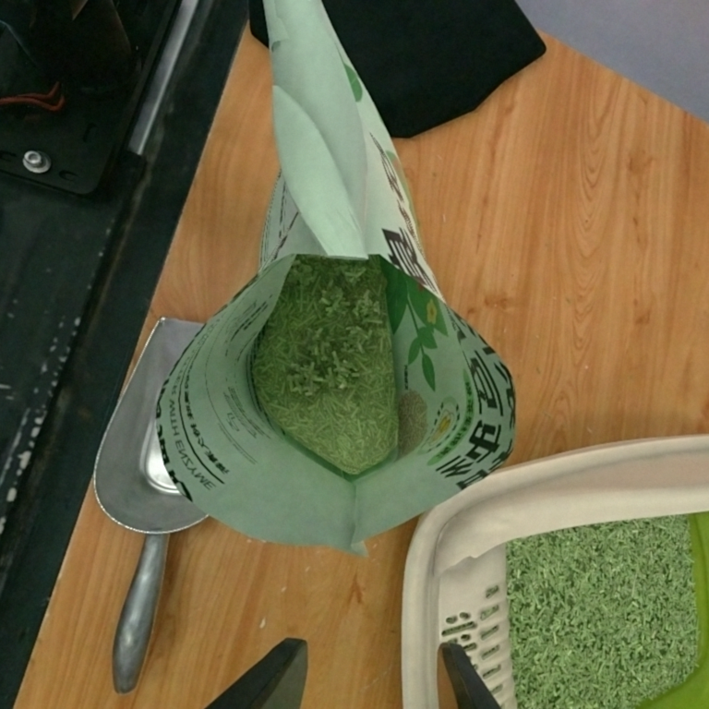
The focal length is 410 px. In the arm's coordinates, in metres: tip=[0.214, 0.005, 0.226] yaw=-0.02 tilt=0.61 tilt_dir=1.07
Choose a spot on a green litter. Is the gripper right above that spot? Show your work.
Green litter: at (309, 372)
Going straight down, the gripper lands at: (306, 470)
Offset right in the picture ≈ -0.007 m
Offset up in the picture ≈ 0.071 m
Picture right, in the arm's axes = (cos(yaw), sin(yaw)) = (cos(-0.02), sin(-0.02)) = (1.000, -0.020)
Picture up, in the arm's axes = (-sin(yaw), cos(yaw)) = (0.020, 1.000)
Move = offset right × picture right + offset up × picture up = -0.007 × (1.000, -0.020) + 0.071 × (0.020, 1.000) = (-0.006, 0.071) m
Goal = tip + move = (0.214, 0.005) + (-0.006, 0.071) = (0.208, 0.076) m
Distance to move = √((-0.006)² + 0.071²) = 0.071 m
Lined up (within 0.02 m)? 0.071 ≥ 0.02, so no
